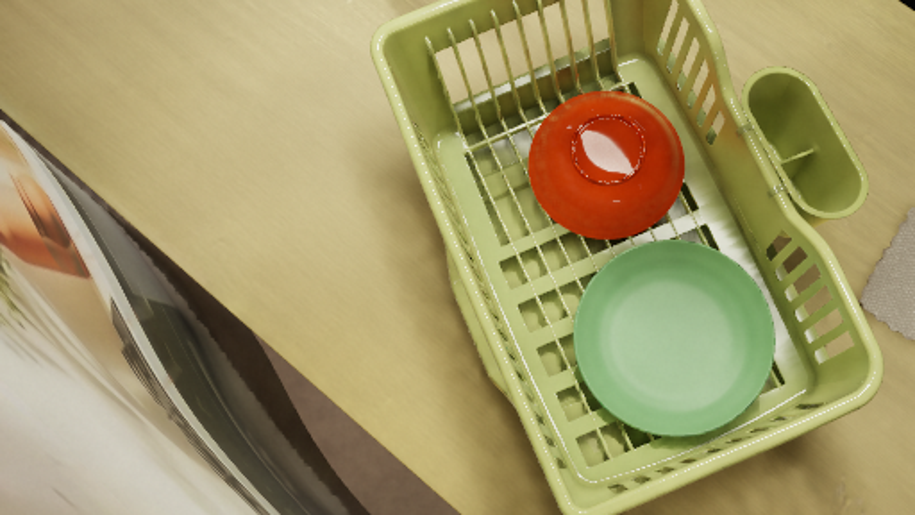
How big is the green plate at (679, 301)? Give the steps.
Real span ≈ 17.9 cm
Edges: (602, 266), (744, 409)
Apparent span = √((744 - 602)² + (409 - 266)²) = 202 px
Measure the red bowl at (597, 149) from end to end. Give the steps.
Real span ≈ 14.7 cm
Edges: (528, 165), (684, 165)
Apparent span = 684 - 528 = 156 px
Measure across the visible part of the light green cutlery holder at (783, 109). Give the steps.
Real span ≈ 14.8 cm
Edges: (752, 73), (838, 219)
Apparent span = √((838 - 752)² + (219 - 73)²) = 169 px
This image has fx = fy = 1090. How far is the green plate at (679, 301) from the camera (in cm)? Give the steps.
Distance = focal length · real span / apparent span = 1090 · 17.9 / 202 = 96.6 cm
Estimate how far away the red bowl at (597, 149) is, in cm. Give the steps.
Distance = focal length · real span / apparent span = 1090 · 14.7 / 156 = 102.7 cm
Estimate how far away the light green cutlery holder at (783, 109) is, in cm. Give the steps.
Distance = focal length · real span / apparent span = 1090 · 14.8 / 169 = 95.5 cm
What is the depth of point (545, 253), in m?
1.054
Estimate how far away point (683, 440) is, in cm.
98.1
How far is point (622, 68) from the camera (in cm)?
106.7
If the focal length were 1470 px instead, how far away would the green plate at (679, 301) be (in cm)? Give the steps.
Distance = focal length · real span / apparent span = 1470 · 17.9 / 202 = 130.3 cm
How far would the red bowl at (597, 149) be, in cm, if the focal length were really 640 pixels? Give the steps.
Distance = focal length · real span / apparent span = 640 · 14.7 / 156 = 60.3 cm
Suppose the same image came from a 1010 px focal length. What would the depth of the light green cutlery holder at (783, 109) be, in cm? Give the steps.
Distance = focal length · real span / apparent span = 1010 · 14.8 / 169 = 88.4 cm
